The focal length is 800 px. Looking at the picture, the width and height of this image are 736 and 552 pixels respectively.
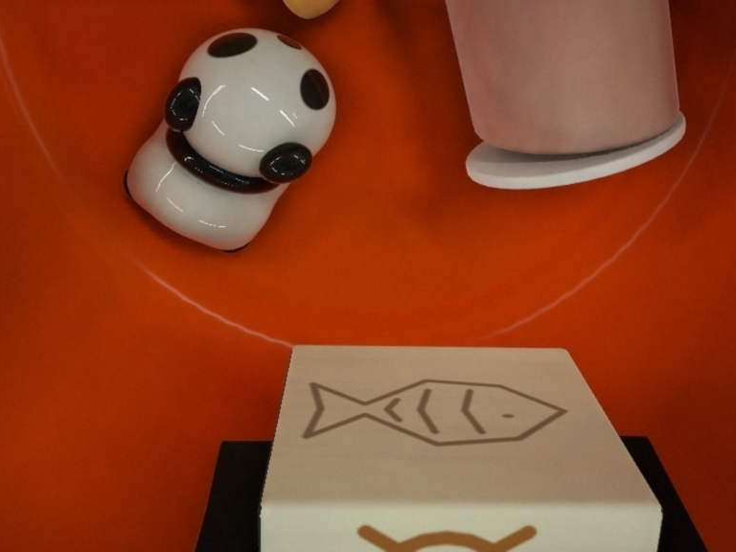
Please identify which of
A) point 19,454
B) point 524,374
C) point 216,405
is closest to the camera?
point 524,374

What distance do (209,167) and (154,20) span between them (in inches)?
1.06

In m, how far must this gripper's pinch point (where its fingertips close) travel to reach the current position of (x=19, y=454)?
0.068

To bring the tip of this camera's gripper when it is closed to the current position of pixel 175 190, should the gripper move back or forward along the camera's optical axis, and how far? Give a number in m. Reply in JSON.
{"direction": "forward", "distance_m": 0.041}

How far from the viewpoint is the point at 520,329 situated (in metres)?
0.146

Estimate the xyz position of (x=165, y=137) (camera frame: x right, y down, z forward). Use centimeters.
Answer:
(-3.1, -2.1, 12.4)

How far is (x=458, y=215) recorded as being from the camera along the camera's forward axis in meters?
0.140

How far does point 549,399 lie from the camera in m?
0.075

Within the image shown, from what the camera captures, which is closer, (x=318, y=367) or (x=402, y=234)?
(x=318, y=367)

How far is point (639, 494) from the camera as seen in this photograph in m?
0.061

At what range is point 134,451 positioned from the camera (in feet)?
0.422

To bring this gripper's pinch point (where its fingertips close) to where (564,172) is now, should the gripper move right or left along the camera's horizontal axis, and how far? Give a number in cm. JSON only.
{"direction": "right", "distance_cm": 1.9}

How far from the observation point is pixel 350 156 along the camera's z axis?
5.35 inches

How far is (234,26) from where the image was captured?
0.414 feet

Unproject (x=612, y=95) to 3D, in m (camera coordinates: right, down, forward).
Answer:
(0.031, -0.023, 0.102)

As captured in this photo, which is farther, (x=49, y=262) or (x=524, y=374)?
(x=49, y=262)

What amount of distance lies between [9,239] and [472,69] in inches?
3.04

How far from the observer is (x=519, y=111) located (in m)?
0.107

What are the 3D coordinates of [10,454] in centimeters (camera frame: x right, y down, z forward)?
(-5.2, 2.6, 11.7)

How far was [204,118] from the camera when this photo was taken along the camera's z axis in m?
0.113

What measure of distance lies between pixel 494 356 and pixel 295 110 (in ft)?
0.162

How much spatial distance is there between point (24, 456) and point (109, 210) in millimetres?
44

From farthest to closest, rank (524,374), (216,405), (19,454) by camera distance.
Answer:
1. (216,405)
2. (19,454)
3. (524,374)

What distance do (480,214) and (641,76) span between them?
4.3 cm

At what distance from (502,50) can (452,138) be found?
31 millimetres

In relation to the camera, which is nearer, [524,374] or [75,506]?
[524,374]

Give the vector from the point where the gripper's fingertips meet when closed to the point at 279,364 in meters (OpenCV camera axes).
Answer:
(-0.023, -0.008, 0.065)
